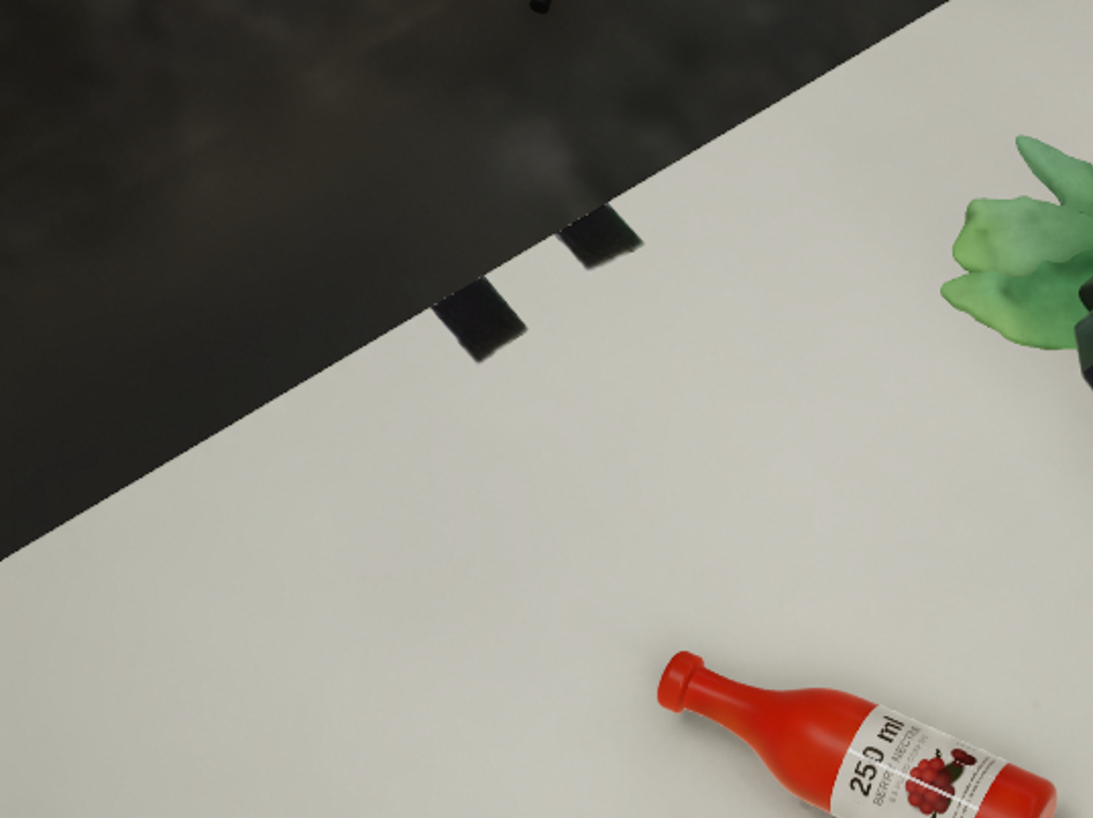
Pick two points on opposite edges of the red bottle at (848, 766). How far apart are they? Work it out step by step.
Real span ≈ 3.2 cm
Endpoints: (828, 813), (877, 704)
Span in pixels = √((877 − 828)² + (813 − 704)²) = 120 px
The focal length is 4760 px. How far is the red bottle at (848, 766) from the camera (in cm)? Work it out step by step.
Distance = focal length × real span ÷ span in pixels = 4760 × 3.2 ÷ 120 = 126.9 cm
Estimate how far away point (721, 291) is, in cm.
135.5
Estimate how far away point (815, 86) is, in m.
1.39
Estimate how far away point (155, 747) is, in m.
1.28
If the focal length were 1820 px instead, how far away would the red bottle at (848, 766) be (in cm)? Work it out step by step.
Distance = focal length × real span ÷ span in pixels = 1820 × 3.2 ÷ 120 = 48.5 cm
